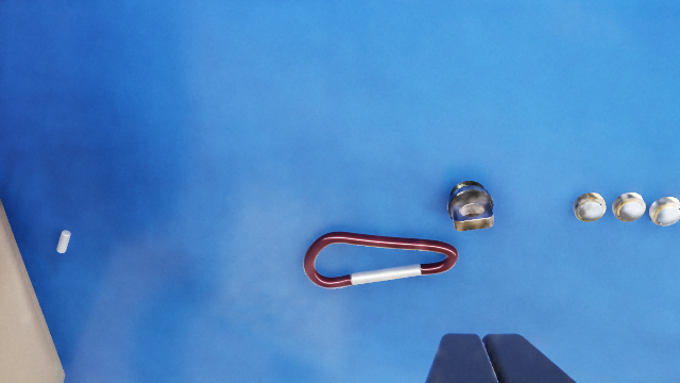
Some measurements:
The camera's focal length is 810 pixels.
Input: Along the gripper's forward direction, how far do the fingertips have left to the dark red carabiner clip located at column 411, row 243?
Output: 12.2cm
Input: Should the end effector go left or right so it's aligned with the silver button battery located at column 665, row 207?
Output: Right
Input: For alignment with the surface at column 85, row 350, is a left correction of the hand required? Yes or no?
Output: Yes
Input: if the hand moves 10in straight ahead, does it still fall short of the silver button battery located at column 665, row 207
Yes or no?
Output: No
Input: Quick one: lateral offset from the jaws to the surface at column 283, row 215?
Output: 3.1cm left
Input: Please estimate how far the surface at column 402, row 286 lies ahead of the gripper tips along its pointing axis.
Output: 12.6cm
